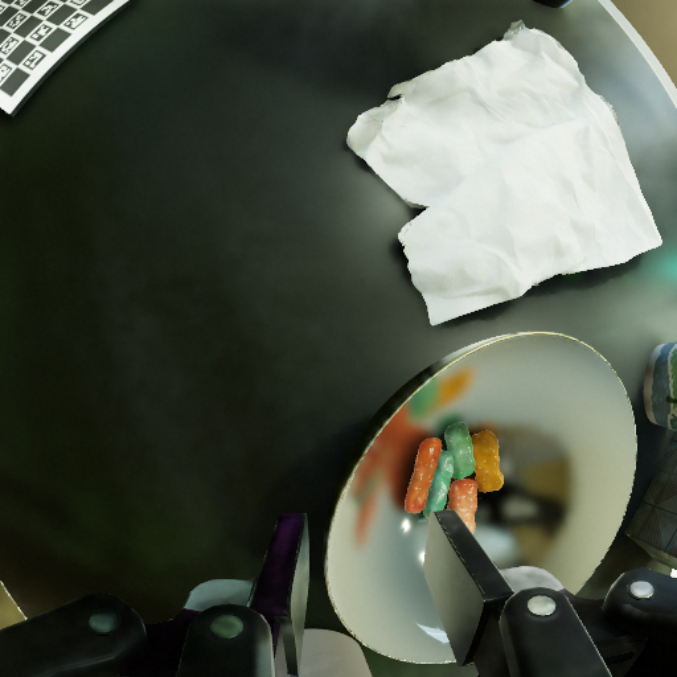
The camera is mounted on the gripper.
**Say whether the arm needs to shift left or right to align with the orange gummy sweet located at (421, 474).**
Right

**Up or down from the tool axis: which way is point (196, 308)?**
Up

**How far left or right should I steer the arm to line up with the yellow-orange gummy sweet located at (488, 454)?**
0.058 m right

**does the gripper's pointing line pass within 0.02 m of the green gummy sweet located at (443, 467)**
Nope

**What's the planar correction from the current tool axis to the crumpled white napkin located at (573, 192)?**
0.120 m right and 0.134 m up

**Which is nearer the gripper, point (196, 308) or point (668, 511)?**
Point (196, 308)

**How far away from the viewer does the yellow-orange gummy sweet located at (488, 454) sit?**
0.133 m

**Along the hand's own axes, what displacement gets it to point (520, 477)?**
0.078 m right, 0.011 m down and 0.056 m forward

